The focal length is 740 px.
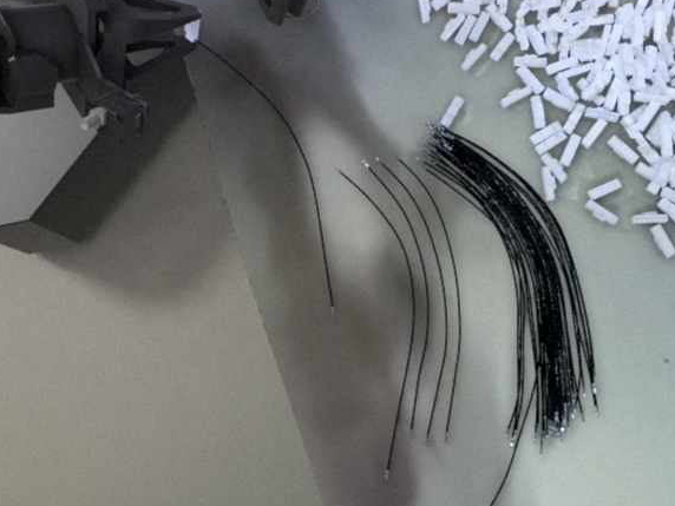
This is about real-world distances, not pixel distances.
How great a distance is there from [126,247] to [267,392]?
365 mm

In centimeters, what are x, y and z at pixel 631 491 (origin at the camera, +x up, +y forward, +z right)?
(-18.5, 58.0, 23.0)

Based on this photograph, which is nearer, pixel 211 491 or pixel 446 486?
pixel 446 486

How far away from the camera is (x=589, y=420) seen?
589 millimetres

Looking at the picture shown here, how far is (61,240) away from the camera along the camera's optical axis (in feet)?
4.23

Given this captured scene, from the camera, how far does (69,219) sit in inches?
49.16

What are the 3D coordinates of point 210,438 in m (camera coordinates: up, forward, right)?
(-0.311, 1.322, -0.213)

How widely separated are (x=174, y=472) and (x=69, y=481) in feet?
0.56

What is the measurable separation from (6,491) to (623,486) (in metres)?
1.08

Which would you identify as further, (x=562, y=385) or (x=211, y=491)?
(x=211, y=491)

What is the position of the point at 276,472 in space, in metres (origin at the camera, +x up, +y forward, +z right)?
(-0.367, 1.310, -0.099)

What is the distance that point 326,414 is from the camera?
596 millimetres

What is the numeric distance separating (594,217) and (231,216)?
1.004ft

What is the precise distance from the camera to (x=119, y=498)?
1312 millimetres

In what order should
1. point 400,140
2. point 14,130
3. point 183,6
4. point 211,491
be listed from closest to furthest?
point 183,6 → point 400,140 → point 14,130 → point 211,491

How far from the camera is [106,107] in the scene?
0.49m

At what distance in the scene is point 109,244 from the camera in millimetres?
1378

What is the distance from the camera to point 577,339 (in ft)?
1.97

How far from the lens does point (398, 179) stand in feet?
2.04

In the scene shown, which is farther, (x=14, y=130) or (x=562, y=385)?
(x=14, y=130)

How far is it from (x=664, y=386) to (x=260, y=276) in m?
0.34

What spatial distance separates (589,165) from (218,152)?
0.32 metres

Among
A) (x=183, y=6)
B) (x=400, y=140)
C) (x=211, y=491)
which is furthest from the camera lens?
(x=211, y=491)
